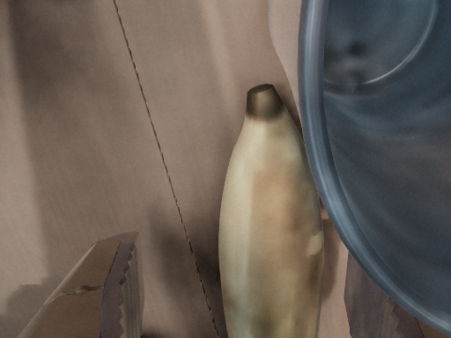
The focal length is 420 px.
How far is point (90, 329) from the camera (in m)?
0.075
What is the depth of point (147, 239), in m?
0.156
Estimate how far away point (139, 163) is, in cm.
14.4
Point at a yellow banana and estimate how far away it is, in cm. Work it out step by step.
Position in the image: (287, 266)
Endpoints: (220, 210), (320, 210)
Apparent size = 320 - 220 = 100 px
Physical size ≈ 3.1 cm
Distance = focal length × physical size / apparent size = 420 × 3.1 / 100 = 13.0 cm
